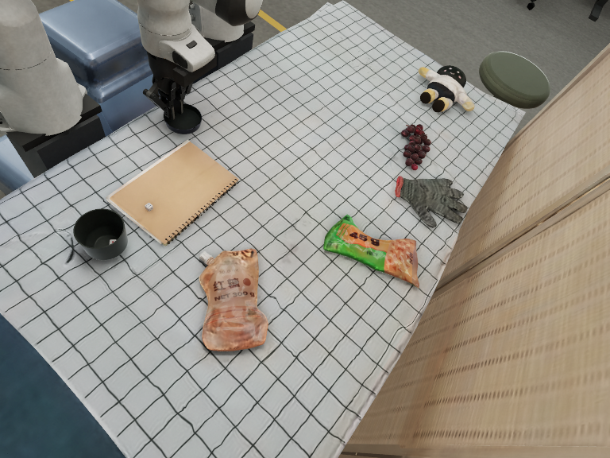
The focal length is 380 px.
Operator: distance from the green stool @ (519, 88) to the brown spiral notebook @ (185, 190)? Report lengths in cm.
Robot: ~137.3 centimeters
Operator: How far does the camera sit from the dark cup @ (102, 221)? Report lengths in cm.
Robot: ~65.7 centimeters
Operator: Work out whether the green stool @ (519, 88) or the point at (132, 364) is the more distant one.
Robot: the green stool @ (519, 88)
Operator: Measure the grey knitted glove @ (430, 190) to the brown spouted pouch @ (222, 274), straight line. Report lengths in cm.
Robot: ~52.6 centimeters
